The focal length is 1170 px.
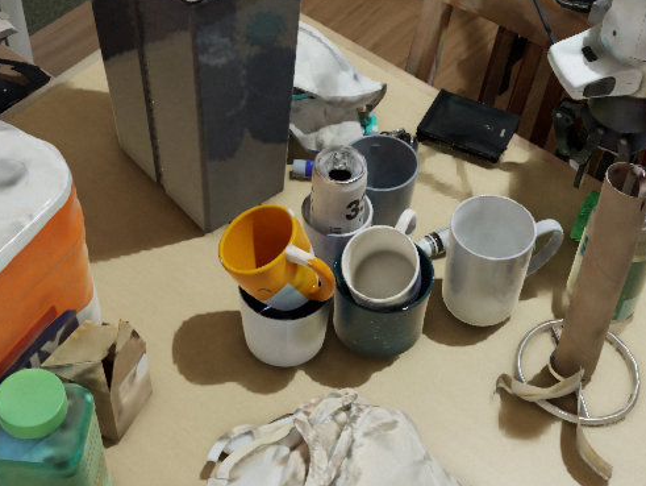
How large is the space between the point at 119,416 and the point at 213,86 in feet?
1.11

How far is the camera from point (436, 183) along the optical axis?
1.41 meters

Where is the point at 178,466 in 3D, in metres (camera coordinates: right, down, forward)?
(-0.142, 0.220, 1.153)

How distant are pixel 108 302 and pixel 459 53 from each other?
1648 millimetres

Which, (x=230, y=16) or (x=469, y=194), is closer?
(x=230, y=16)

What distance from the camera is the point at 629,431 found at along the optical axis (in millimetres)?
1194

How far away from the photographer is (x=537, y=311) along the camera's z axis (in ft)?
4.23

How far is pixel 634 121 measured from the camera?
1.18 meters

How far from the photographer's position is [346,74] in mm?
1387

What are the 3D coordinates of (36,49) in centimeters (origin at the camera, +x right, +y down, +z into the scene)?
(-66.3, -44.7, 270.8)

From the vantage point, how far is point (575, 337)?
1171mm

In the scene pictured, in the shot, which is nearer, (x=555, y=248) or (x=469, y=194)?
(x=555, y=248)

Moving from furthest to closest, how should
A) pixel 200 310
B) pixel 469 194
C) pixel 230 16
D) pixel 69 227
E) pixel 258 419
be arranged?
pixel 469 194 > pixel 200 310 > pixel 258 419 > pixel 230 16 > pixel 69 227

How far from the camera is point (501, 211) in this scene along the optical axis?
4.079 feet

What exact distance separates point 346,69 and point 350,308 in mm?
342

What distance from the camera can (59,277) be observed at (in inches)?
40.89

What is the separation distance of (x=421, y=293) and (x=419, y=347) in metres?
0.06
